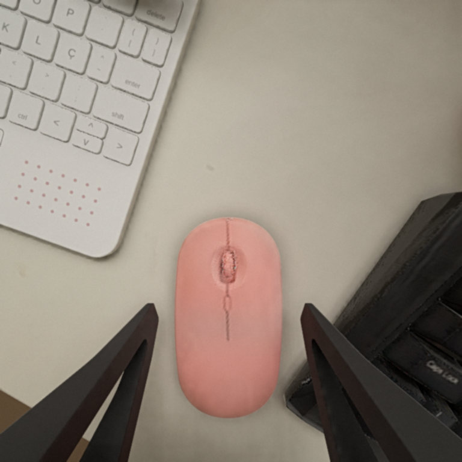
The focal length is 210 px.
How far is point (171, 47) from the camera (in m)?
0.109
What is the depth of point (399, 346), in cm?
9.7
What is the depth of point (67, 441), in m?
0.050
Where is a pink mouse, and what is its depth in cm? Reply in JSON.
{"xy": [228, 258], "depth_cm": 10.3}
